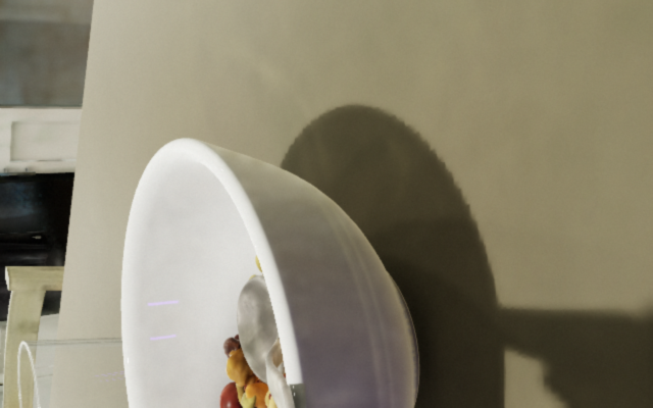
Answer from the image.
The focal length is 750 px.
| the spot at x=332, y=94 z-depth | 12.0 inches. |
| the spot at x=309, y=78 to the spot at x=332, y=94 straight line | 0.8 inches. |
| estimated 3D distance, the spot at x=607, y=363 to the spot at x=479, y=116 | 3.2 inches. |
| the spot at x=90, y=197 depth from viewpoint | 26.3 inches. |
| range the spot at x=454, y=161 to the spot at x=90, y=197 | 19.5 inches. |
